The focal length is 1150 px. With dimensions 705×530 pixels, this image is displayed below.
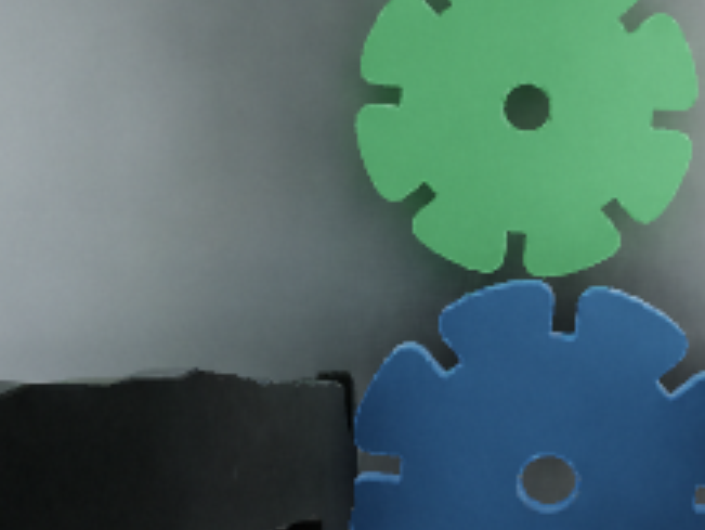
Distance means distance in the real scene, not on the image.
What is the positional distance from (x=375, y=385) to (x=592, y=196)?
0.03 m

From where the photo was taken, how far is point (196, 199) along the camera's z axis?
0.12m

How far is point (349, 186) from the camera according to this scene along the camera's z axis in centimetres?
11.6

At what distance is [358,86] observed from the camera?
11.4 centimetres

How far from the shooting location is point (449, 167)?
0.11 metres

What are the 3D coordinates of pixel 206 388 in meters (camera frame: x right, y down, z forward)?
(-0.007, 0.006, 0.059)

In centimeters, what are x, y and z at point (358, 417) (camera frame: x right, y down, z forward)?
(0.1, 1.2, 9.6)

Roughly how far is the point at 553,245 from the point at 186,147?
37mm

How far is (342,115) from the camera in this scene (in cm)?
11.5

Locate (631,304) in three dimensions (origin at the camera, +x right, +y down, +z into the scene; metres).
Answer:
(0.022, 0.003, 0.091)

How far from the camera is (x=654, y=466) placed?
9.2 centimetres

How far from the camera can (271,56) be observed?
0.378 ft

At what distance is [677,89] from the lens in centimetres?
10.6

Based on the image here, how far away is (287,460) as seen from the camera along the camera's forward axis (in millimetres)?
75
